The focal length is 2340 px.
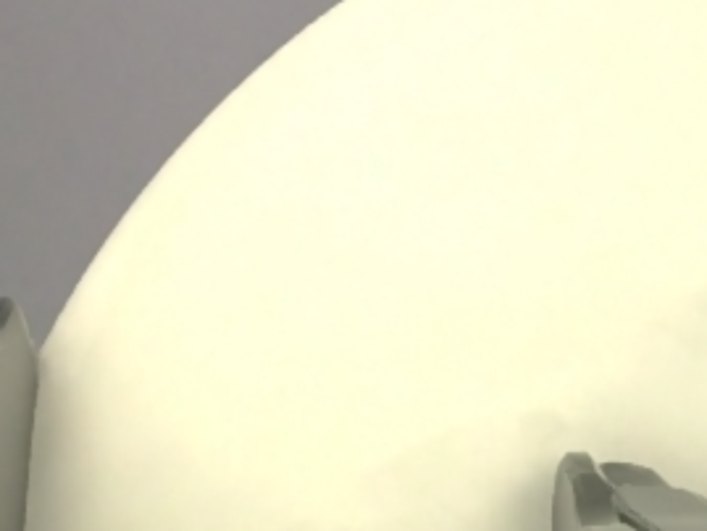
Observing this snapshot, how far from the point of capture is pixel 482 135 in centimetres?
13.7

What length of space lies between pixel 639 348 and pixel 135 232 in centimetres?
2.9

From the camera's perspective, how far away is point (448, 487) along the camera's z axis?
12.6 cm

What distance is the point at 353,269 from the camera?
0.133m

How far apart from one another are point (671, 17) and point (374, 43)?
1.8 cm

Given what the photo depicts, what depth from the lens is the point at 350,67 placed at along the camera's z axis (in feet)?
0.455

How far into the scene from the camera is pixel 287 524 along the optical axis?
0.125 meters

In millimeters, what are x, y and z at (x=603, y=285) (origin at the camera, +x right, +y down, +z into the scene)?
(14, 1, 132)

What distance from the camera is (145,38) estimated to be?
53.1 cm

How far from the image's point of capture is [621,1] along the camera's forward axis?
0.463 feet

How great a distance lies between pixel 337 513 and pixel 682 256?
2.5cm

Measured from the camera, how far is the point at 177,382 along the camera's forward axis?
0.129 m

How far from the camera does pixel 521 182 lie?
135mm

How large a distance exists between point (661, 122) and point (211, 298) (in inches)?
1.12

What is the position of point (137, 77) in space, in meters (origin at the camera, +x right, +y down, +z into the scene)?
(-0.050, -0.043, 0.540)

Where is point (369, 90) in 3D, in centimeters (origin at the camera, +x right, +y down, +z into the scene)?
(0.1, -1.0, 13.8)
